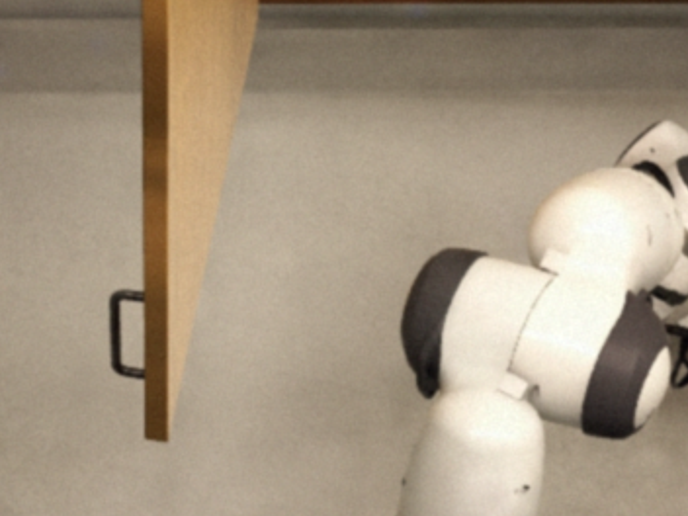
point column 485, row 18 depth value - 12 feet.
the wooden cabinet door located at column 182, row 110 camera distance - 9 feet.
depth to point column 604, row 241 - 9 feet.
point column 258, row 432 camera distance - 12 feet.
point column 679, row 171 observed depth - 11 feet.
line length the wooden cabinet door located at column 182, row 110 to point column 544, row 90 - 4 feet.
